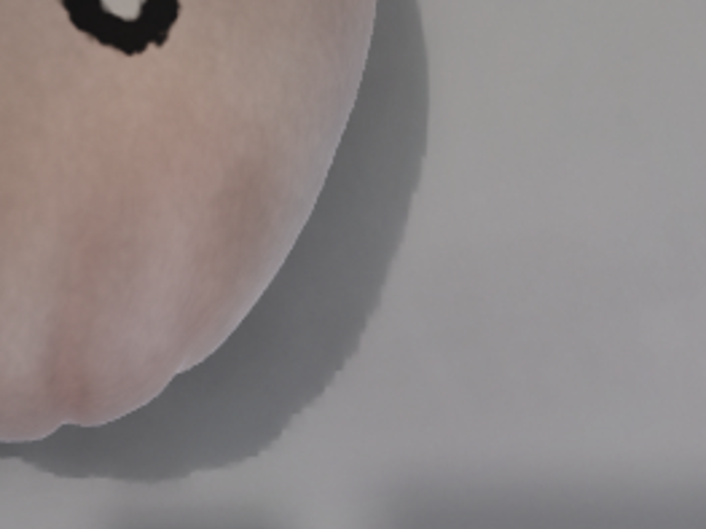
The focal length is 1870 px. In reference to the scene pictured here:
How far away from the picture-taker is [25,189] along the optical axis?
15.7 cm

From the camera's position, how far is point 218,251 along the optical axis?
16.9 centimetres

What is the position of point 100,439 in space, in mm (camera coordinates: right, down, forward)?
(-31, 21, 226)

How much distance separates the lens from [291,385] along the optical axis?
23.2cm

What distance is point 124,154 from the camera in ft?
0.526

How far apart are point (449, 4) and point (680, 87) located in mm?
32

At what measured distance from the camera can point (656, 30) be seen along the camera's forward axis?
24.6 cm

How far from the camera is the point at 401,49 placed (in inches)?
9.42

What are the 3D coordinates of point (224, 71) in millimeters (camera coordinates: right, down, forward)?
(-12, -17, 167)

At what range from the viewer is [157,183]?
162 millimetres

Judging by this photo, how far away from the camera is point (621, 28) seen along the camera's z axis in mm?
245

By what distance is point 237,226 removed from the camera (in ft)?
0.558

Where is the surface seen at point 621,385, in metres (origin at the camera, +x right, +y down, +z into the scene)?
(0.034, 0.015, 0.240)
